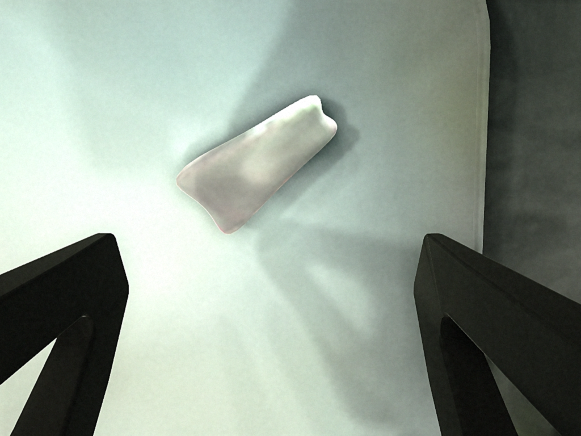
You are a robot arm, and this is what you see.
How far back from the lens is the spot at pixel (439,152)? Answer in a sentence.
The spot at pixel (439,152) appears at a camera distance of 4.2 in.
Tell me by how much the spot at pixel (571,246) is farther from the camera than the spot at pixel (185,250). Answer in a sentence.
The additional distance from the camera to the spot at pixel (571,246), beyond the spot at pixel (185,250), is 1.4 in.
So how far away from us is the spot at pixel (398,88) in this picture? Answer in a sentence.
Along the camera's viewing axis, the spot at pixel (398,88) is 3.9 in out.
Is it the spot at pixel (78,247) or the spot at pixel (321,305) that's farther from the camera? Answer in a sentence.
Given the spot at pixel (78,247) and the spot at pixel (321,305), the farther one from the lens is the spot at pixel (321,305).
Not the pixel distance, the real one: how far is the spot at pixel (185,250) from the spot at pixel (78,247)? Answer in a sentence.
In the real scene, the spot at pixel (185,250) and the spot at pixel (78,247) are separated by 2.0 in, point to point.
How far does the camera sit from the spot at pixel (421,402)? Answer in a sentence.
The estimated depth of the spot at pixel (421,402) from the camera is 5.7 in.
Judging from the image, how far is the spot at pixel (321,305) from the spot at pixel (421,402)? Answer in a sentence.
From the spot at pixel (321,305) to the spot at pixel (421,402) it is 2.1 in.
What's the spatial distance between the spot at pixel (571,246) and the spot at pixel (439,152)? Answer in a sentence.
The distance of the spot at pixel (571,246) from the spot at pixel (439,152) is about 3.3 in.
